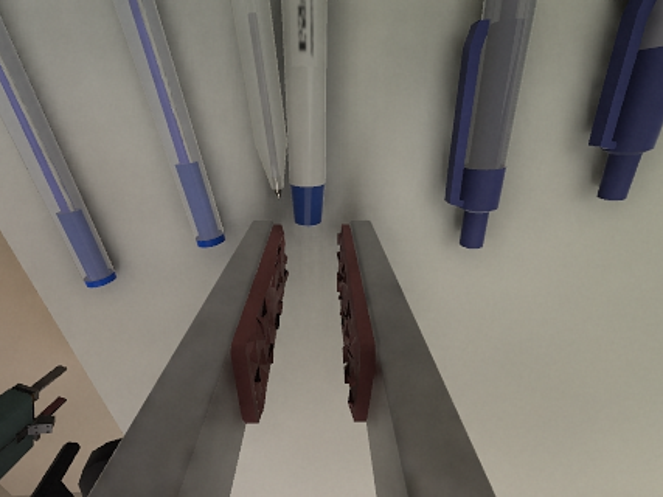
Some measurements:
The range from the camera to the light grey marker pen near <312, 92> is 0.059 metres.
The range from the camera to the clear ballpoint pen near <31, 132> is 0.063 metres.
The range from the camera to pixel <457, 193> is 0.072 metres.
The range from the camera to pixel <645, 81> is 0.061 metres.
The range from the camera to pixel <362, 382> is 0.040 metres.
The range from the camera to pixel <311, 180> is 0.067 metres.
